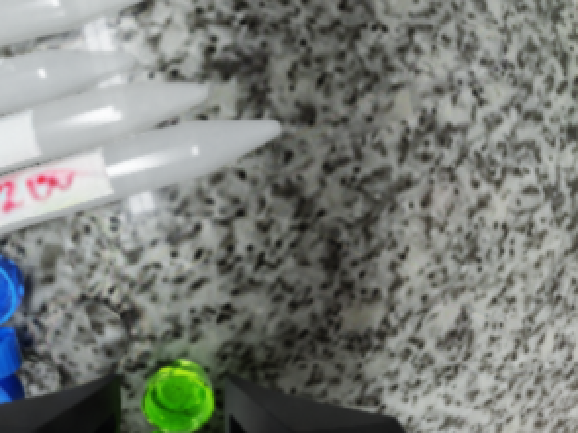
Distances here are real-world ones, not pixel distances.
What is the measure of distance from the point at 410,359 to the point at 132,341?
0.097 m

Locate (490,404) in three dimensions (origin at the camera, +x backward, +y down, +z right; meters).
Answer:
(-0.176, 0.077, 0.088)

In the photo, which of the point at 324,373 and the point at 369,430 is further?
the point at 324,373

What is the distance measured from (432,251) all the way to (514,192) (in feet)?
0.132

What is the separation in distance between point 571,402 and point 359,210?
0.513 ft

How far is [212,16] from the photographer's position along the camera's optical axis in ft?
0.414

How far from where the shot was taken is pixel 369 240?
0.488 ft

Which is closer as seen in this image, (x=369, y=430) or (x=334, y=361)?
(x=369, y=430)

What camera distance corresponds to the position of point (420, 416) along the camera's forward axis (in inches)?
6.59

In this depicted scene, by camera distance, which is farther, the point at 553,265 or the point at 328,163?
the point at 553,265

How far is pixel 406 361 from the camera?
0.527ft

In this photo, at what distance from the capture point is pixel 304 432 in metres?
0.066

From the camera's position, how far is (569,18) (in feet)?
0.513

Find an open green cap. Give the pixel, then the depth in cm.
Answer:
(173, 384), 14.0 cm

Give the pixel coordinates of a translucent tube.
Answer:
[0, 136]

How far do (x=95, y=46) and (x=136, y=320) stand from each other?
0.274ft

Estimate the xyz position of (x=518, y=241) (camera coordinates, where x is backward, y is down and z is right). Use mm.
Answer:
(-164, 10, 87)

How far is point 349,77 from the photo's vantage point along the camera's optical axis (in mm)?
139

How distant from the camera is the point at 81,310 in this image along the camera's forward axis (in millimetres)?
131
